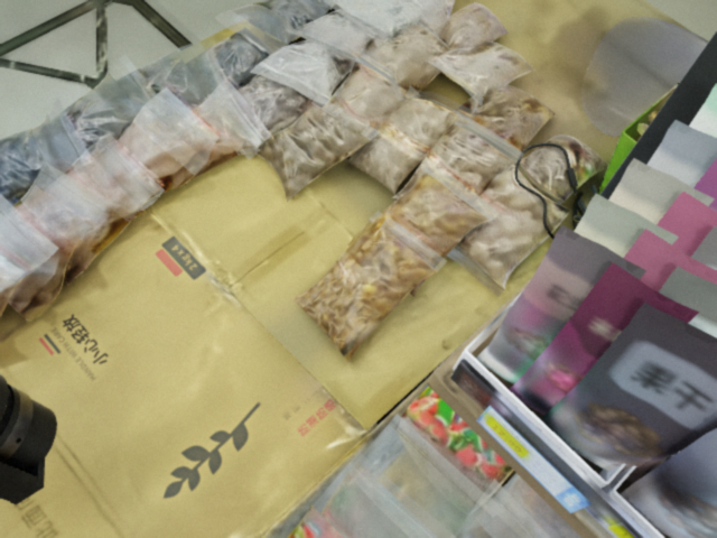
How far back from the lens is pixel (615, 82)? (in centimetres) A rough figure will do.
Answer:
The camera is 127 centimeters from pixel (615, 82).
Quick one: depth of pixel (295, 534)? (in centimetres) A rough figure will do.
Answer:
The camera is 79 centimeters from pixel (295, 534).
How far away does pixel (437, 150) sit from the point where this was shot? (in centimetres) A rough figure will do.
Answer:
107 centimeters or so.
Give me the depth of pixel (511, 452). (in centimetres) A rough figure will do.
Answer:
It's about 52 centimeters away.
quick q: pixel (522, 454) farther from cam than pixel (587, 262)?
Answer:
yes
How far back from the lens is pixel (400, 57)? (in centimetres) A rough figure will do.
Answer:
Approximately 113 centimeters.
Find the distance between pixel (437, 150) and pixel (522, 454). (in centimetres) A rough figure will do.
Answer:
Approximately 64 centimeters.
